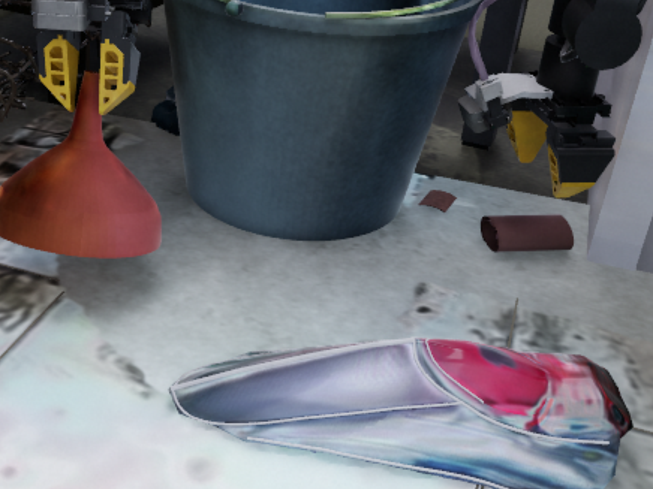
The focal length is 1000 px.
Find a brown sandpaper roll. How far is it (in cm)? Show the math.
Position in the image: (514, 232)
Opposite edges: (480, 234), (572, 232)
Size in pixels = sqrt((572 - 480)^2 + (234 - 232)^2) = 92 px
Physical size ≈ 9.5 cm
Distance = focal length * physical size / size in pixels = 1000 * 9.5 / 92 = 103.3 cm
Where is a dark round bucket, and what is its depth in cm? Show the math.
Position in the image: (267, 109)
Opposite edges: (173, 83), (445, 83)
Size in pixels = 445 - 173 = 272 px
Physical size ≈ 27.3 cm
Distance = focal length * physical size / size in pixels = 1000 * 27.3 / 272 = 100.4 cm
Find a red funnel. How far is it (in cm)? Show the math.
Position in the image: (86, 219)
Opposite edges: (46, 152), (161, 236)
Size in pixels = sqrt((161 - 46)^2 + (236 - 152)^2) = 142 px
Physical size ≈ 12.4 cm
Distance = focal length * physical size / size in pixels = 1000 * 12.4 / 142 = 87.3 cm
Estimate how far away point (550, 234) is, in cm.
105.9
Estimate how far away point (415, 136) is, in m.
1.025
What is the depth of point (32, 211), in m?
0.845
